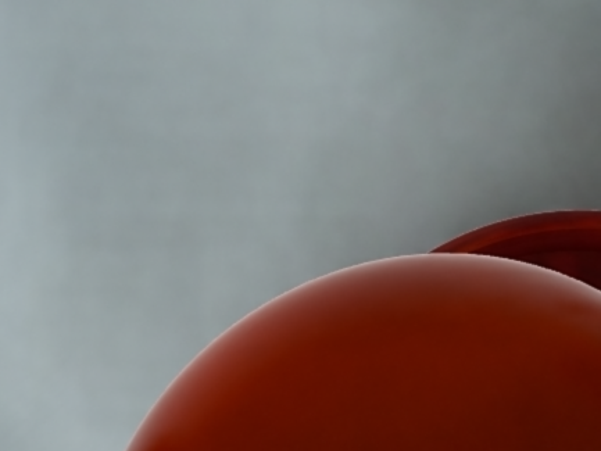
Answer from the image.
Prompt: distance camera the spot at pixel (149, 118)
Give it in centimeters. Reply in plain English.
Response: Roughly 27.2 centimeters.

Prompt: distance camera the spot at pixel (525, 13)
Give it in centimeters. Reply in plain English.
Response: Roughly 27.1 centimeters.

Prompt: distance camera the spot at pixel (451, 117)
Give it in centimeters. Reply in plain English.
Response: Roughly 26.9 centimeters.

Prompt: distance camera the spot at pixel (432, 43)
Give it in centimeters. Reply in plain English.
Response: Roughly 27.1 centimeters.

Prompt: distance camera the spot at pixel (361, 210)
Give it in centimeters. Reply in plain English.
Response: Roughly 26.8 centimeters.

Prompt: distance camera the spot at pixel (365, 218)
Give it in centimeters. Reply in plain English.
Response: Roughly 26.7 centimeters.

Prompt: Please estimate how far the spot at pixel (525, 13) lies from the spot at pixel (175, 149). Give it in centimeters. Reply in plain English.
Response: Approximately 8.5 centimeters.

